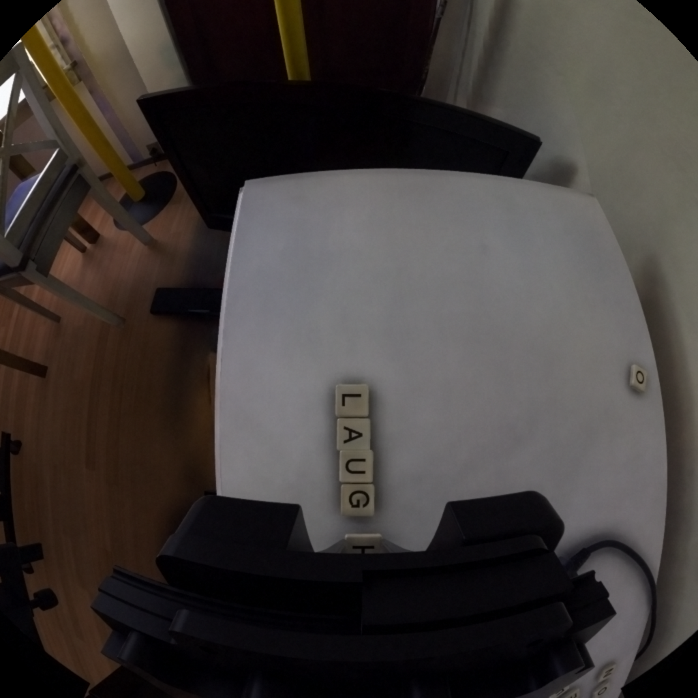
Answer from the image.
If I'm looking through this camera, how far away is the letter tile @ (350, 437)? Use a full sentence. The letter tile @ (350, 437) has a depth from the camera of 6.7 inches.
How far into the scene is the black power cable @ (573, 562), counting from the camera? Use a full sentence. From the lens, the black power cable @ (573, 562) is about 5.3 inches away.
What is the distance between the camera and the spot at (519, 90)? Use a full sentence. In this image, the depth of the spot at (519, 90) is roughly 17.0 inches.
Depth to the spot at (38, 198), please. Use a full sentence. The spot at (38, 198) appears at a camera distance of 16.5 inches.
how far away is the black power cable @ (573, 562) from the spot at (102, 171)
Use a full sentence. The Euclidean distance from the spot at (102, 171) to the black power cable @ (573, 562) measures 78.7 inches.
depth of the spot at (102, 171)
Use a full sentence. The distance between the lens and the spot at (102, 171) is 41.8 inches.
